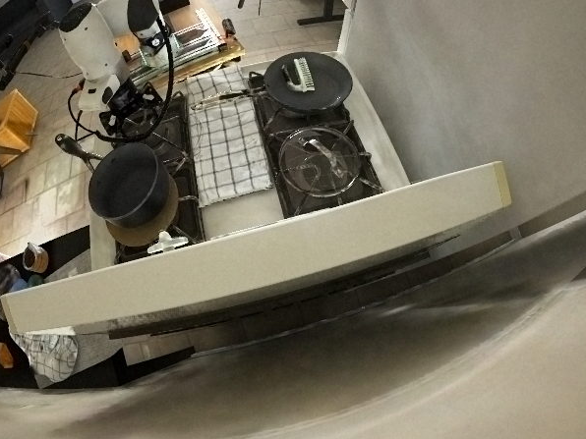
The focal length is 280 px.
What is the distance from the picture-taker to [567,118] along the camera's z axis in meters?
0.203

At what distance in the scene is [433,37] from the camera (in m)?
0.391

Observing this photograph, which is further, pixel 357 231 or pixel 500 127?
pixel 500 127

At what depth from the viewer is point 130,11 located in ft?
1.150

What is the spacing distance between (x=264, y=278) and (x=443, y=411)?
0.210 meters

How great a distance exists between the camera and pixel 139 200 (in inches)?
20.72

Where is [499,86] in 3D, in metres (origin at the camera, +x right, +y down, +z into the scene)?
(0.301, -0.194, 0.297)

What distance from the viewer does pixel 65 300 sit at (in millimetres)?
252

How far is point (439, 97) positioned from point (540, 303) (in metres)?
0.398

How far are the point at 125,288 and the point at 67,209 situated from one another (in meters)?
1.899

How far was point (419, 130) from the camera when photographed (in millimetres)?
546

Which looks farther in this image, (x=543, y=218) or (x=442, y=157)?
(x=543, y=218)

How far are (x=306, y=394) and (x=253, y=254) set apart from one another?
0.225 metres

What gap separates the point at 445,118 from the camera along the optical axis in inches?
17.61

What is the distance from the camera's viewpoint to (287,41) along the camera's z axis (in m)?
2.015

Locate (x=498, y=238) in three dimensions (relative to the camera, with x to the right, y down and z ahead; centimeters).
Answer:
(135.5, 12.3, 150.3)

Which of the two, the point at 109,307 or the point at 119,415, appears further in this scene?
the point at 119,415
